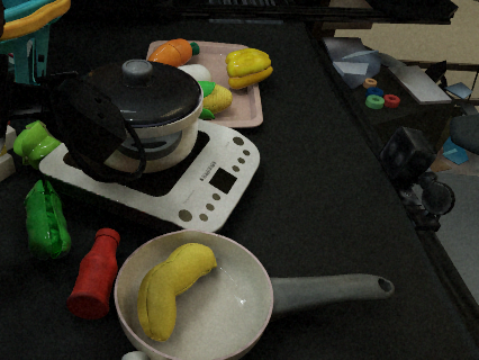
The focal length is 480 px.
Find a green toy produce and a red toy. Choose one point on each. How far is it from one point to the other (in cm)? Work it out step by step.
Green toy produce: pixel (30, 141), depth: about 47.4 cm
Red toy: pixel (96, 287), depth: about 35.7 cm
Gap across the image: about 14.6 cm
Depth gap = 47.4 - 35.7 = 11.7 cm
Straight-line distance = sqrt(gap across the image^2 + depth gap^2) = sqrt(14.6^2 + 11.7^2) = 18.7 cm
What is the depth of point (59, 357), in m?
0.344
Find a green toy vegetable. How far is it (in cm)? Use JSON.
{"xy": [63, 237], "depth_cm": 39.5}
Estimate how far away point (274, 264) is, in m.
0.419
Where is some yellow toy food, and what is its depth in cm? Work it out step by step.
Pixel: (160, 309)
Edge pixels: (142, 327), (198, 244)
Apparent size = sqrt((198 - 142)^2 + (327 - 244)^2) = 100 px
Real size: about 7.8 cm
Distance = focal length * real size / apparent size = 480 * 7.8 / 100 = 37.4 cm
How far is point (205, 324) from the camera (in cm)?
36.7
